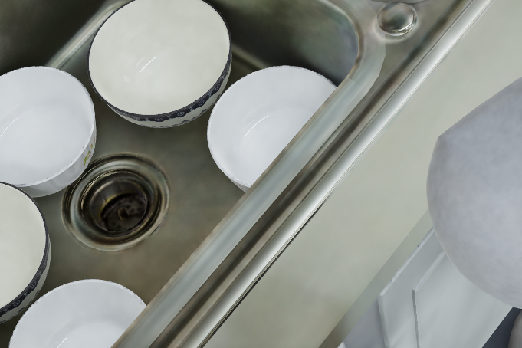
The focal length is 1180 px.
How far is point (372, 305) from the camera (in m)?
1.048
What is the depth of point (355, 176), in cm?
97.5
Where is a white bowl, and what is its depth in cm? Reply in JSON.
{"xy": [23, 128], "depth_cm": 128.4}
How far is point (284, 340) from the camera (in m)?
0.915
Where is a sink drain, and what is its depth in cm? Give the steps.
Position in the image: (123, 202)
Edge pixels: (85, 221), (150, 188)
Apparent size = sqrt((150 - 85)^2 + (221 - 188)^2) = 73 px
Real size ≈ 7.6 cm
Distance from the camera = focal length * real size / apparent size = 1180 * 7.6 / 73 = 122.8 cm
